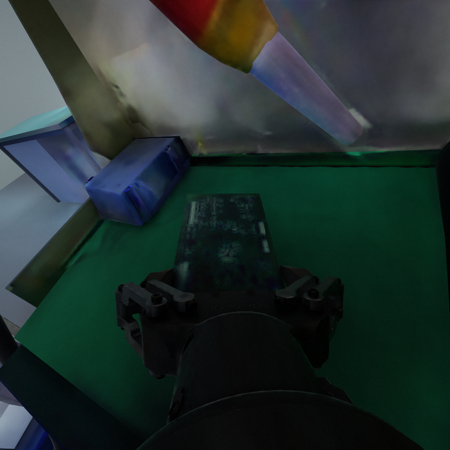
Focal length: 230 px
Query: how far the blue plastic box near column 136, row 177 from gripper fingers
Report lengths in centimetres. Use a full sentence.
Result: The straight-line distance between the gripper tips and the blue plastic box near column 136, row 177 is 28 cm.
